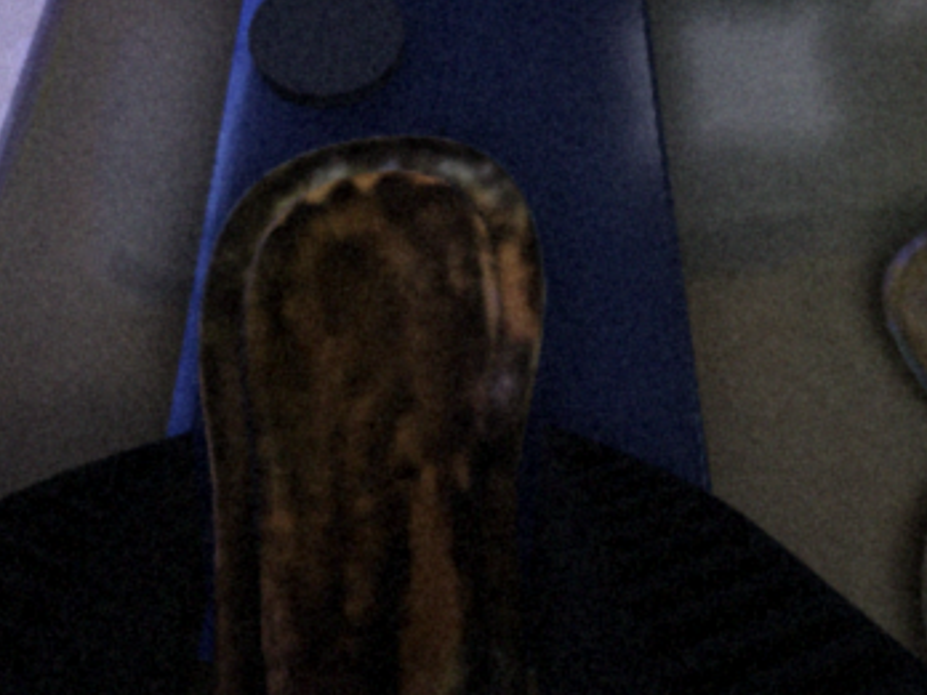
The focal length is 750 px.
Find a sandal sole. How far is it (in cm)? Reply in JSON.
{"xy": [416, 635], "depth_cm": 7.9}
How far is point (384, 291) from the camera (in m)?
0.096
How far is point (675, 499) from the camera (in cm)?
6.8
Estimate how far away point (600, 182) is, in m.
0.124
